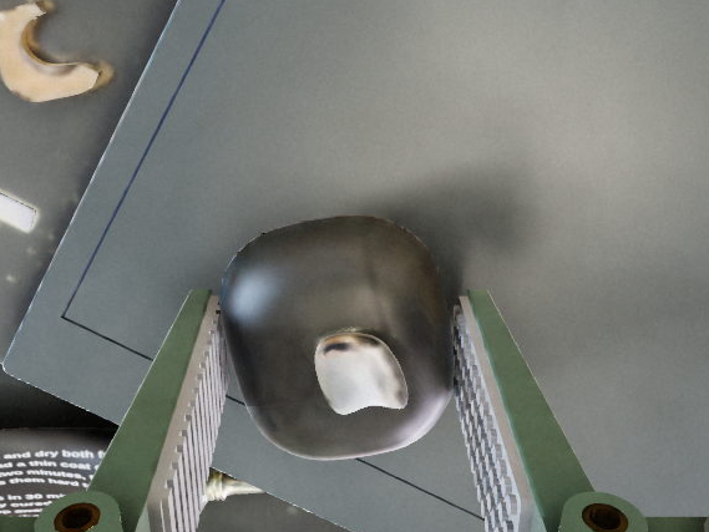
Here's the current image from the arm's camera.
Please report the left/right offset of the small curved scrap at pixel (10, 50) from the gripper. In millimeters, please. 80 mm to the left
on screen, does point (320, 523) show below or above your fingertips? below
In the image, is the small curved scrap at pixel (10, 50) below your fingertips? no
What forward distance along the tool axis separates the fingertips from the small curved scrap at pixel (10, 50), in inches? around 1.5 in
